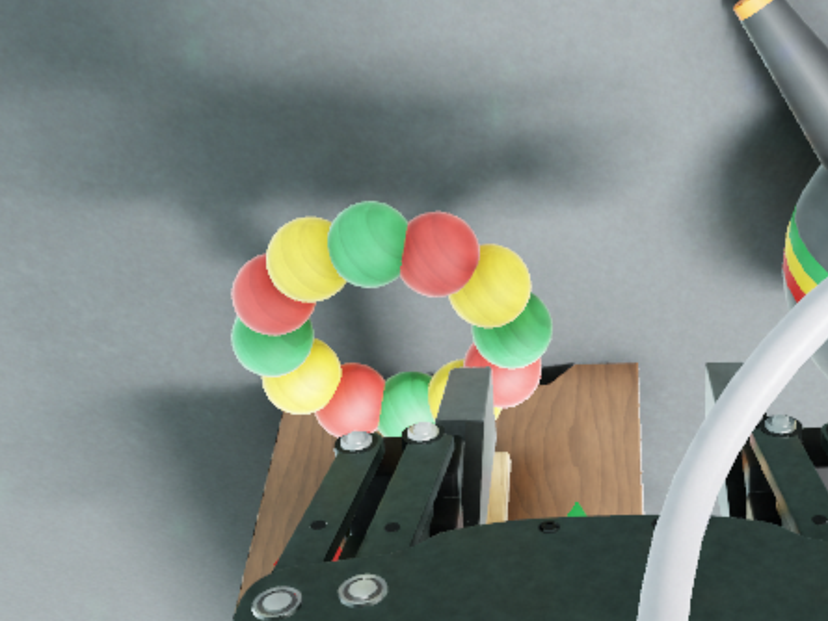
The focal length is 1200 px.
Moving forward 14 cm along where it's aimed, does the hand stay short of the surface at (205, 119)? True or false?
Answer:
false
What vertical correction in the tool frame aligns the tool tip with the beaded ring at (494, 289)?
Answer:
1.7 cm up
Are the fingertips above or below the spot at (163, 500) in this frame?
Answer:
above
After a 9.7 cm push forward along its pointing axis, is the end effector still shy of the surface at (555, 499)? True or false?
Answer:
false
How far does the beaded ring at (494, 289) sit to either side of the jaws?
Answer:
1.9 cm left
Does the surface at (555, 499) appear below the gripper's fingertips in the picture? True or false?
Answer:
true
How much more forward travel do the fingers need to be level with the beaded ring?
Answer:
1.4 cm
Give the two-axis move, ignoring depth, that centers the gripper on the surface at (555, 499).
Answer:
0.9 cm left, 6.2 cm down
